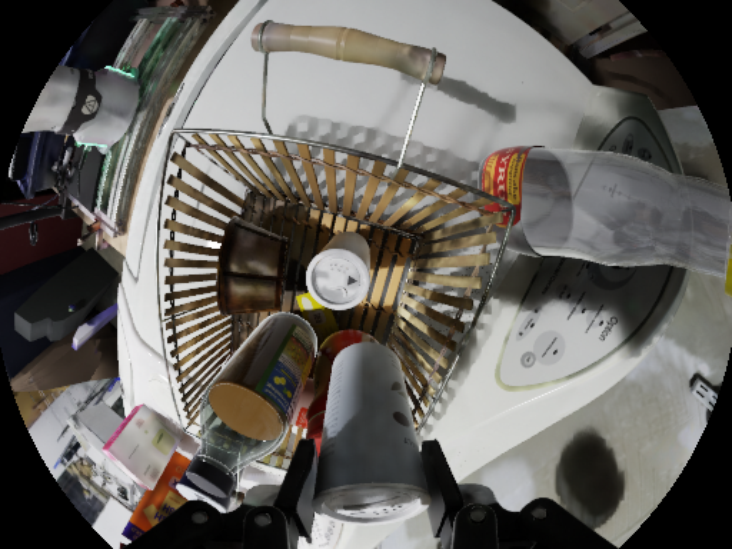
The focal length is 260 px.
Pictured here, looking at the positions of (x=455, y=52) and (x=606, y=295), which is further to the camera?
(x=455, y=52)

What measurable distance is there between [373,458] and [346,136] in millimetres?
249

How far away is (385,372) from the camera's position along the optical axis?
0.381 feet

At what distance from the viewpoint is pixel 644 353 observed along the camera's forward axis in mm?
134

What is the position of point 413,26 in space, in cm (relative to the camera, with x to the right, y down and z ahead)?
(5.2, -27.1, 18.4)

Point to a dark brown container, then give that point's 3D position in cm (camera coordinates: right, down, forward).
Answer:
[248, 248], at (-9.1, -2.0, 18.4)

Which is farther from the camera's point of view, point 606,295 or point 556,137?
point 556,137

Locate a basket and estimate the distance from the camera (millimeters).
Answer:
(262, 39), 90 millimeters

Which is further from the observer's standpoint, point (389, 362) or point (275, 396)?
point (275, 396)

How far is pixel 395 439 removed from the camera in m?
0.077

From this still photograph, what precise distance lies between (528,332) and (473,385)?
0.083 meters

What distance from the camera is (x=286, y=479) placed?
0.206ft

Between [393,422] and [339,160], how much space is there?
0.223m

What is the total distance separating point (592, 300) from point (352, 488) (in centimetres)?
24.9

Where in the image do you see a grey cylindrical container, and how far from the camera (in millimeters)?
(358,489), 57 millimeters

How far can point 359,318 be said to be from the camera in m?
0.270

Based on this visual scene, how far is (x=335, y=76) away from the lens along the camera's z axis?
8.07 inches

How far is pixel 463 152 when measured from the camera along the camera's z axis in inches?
8.89

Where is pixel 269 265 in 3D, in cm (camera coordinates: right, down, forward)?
(-7.5, -0.7, 19.0)

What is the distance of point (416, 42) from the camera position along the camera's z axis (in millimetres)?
191
